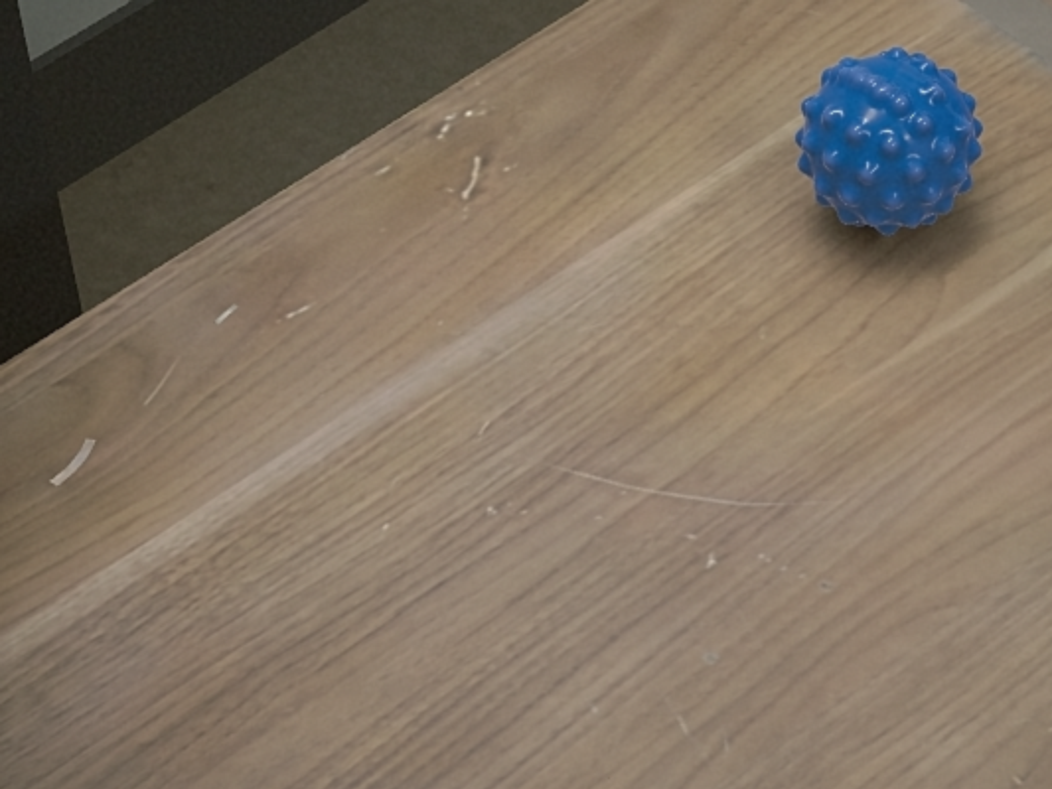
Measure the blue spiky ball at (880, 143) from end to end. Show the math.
Real size ≈ 6.2 cm
Edges: (797, 160), (980, 123)
Size in the image = sqrt((980 - 797)^2 + (160 - 123)^2) = 187 px
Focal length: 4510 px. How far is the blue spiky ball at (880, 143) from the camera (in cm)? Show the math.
Depth = focal length * real size / size in the image = 4510 * 6.2 / 187 = 149.5 cm
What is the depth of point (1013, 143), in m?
1.539
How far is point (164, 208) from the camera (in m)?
2.795
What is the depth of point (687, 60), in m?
1.574
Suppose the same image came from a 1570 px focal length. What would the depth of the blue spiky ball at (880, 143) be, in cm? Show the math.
Depth = focal length * real size / size in the image = 1570 * 6.2 / 187 = 52.1 cm
